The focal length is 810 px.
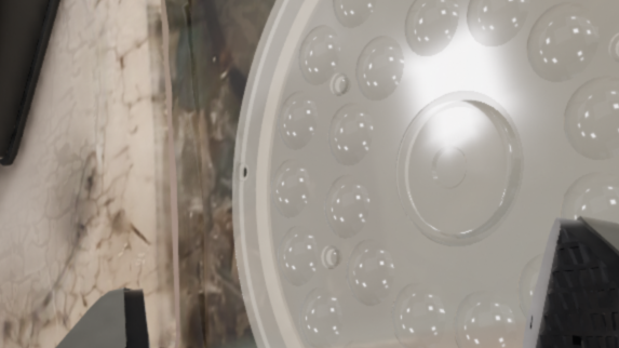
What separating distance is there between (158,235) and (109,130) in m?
0.061

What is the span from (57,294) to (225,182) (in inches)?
4.82

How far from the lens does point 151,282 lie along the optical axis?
1.023 ft

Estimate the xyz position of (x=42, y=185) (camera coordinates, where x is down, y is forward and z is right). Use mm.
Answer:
(5, 392, -128)

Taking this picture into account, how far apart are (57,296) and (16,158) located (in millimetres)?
87

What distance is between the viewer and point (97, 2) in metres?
0.363

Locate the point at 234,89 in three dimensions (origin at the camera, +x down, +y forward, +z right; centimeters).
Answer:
(-3.1, 29.8, -2.7)

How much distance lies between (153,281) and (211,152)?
54 millimetres

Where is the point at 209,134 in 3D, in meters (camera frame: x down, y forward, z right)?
(-0.015, 0.308, -0.038)

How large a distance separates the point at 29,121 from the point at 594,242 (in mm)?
370

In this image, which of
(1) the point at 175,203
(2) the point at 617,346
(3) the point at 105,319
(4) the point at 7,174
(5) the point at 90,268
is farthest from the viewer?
(4) the point at 7,174

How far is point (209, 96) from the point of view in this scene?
31.0 centimetres

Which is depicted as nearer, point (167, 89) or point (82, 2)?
point (167, 89)

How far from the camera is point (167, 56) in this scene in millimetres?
330

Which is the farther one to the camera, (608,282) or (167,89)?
(167,89)

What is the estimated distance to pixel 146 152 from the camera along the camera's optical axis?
0.322m

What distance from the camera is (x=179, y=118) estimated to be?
321 mm

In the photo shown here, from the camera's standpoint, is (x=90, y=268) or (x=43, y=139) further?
(x=43, y=139)

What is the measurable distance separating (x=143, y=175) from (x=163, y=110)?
27mm

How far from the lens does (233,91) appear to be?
29.9cm

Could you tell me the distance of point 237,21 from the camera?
11.83 inches

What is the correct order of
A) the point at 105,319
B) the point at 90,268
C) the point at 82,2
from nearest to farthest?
the point at 105,319, the point at 90,268, the point at 82,2

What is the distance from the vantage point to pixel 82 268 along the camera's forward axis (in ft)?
1.164
